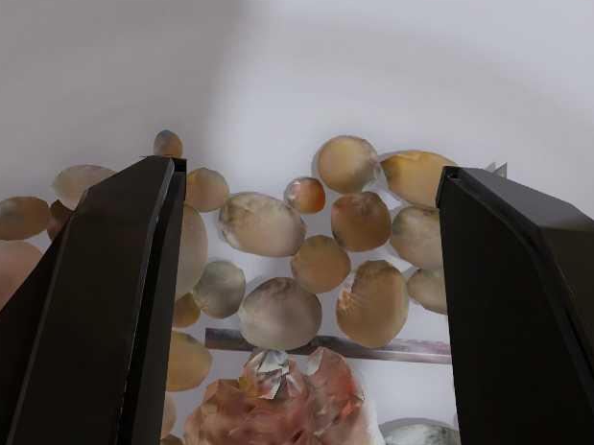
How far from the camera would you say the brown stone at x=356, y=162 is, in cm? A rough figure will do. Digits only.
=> 13
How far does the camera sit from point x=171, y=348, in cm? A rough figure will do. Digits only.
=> 15
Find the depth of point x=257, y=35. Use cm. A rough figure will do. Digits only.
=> 12
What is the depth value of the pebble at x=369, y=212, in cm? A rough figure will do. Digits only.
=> 14
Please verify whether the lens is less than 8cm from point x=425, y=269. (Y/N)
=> N
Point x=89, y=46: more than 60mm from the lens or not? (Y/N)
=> Y
